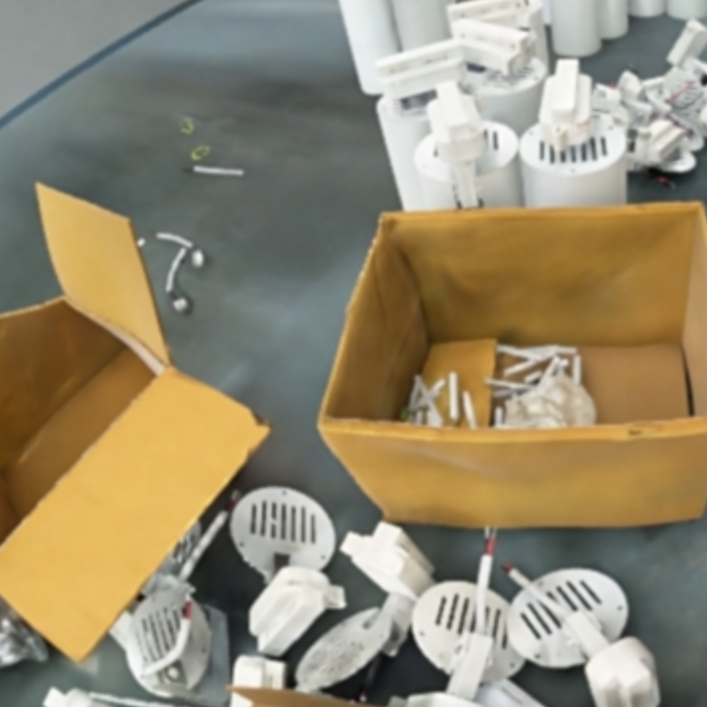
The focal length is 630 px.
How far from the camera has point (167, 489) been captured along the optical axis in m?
0.40

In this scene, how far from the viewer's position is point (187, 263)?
80.6 cm

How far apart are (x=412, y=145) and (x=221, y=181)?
1.523ft

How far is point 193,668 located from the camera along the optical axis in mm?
415

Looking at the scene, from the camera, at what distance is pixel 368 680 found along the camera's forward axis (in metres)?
0.42

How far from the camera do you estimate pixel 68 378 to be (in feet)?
2.22

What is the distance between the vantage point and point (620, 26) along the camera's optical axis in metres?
0.90

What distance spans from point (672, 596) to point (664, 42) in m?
0.90

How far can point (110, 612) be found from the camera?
0.35 m

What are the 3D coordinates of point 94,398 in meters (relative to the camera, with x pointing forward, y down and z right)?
(0.679, 0.062, -0.294)

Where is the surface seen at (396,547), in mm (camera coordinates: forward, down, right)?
(407, 129, 24)

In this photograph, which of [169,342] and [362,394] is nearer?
[362,394]

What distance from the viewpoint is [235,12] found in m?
1.51

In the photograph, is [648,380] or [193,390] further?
[648,380]

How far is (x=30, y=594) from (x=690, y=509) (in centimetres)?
46.0

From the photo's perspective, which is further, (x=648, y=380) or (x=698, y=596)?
(x=648, y=380)

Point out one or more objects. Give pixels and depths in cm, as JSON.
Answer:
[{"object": "white fixture", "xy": [616, 696], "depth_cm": 32.2}, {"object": "cardboard box", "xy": [48, 445], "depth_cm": 65.1}]

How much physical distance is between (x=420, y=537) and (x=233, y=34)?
4.326 ft
